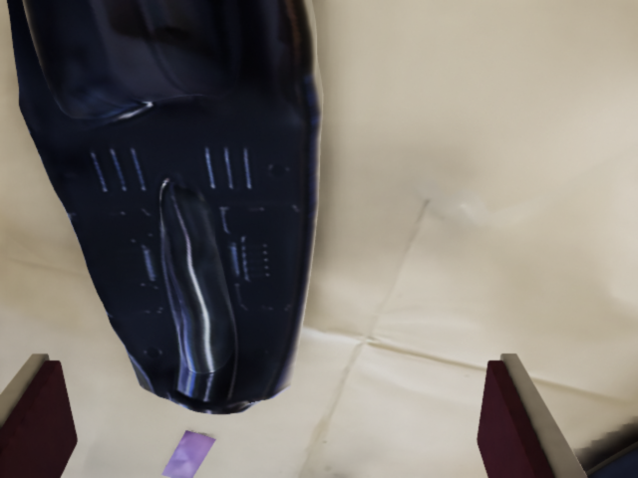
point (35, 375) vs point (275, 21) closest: point (35, 375)
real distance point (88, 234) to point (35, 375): 0.08 m
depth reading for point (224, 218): 0.20 m
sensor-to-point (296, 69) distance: 0.16 m
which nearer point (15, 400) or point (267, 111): point (15, 400)
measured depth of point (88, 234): 0.20 m
